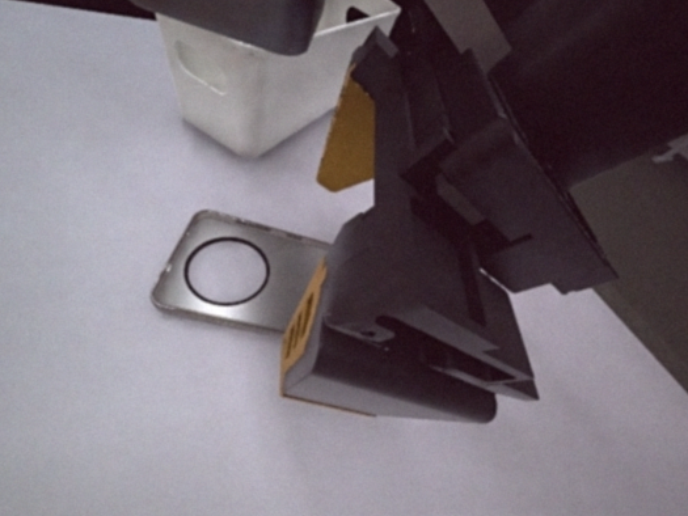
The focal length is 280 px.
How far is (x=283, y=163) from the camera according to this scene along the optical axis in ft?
0.856

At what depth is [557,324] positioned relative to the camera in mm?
261

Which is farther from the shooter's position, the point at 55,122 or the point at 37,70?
the point at 37,70

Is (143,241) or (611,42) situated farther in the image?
(143,241)

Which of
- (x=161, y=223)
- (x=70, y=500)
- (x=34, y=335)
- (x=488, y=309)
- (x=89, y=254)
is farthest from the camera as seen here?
(x=161, y=223)

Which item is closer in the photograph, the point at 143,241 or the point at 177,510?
the point at 177,510

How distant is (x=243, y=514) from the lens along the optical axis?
0.125 m

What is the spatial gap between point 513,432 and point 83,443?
24.0 centimetres

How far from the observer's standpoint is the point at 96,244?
167 millimetres

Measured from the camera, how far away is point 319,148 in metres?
0.290

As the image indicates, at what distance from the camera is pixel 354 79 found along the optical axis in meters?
0.122

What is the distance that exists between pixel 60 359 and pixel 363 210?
0.223 meters

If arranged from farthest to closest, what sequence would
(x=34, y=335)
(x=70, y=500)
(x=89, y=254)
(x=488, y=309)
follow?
(x=89, y=254)
(x=34, y=335)
(x=70, y=500)
(x=488, y=309)

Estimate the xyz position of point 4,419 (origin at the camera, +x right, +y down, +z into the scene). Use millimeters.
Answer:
(-146, 70, 116)

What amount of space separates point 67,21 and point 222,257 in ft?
1.043

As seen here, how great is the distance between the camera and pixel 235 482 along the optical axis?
0.427ft

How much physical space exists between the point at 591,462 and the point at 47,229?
1.254 ft

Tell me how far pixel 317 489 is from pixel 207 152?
0.251 m

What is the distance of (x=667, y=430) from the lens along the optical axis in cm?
23.5

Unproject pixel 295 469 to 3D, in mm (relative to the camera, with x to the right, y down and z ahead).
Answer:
(-25, 107, 140)

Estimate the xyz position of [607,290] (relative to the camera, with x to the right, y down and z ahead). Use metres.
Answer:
(1.360, 0.165, 1.492)

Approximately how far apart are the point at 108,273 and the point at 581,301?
402 mm

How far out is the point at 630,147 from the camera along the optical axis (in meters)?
0.060
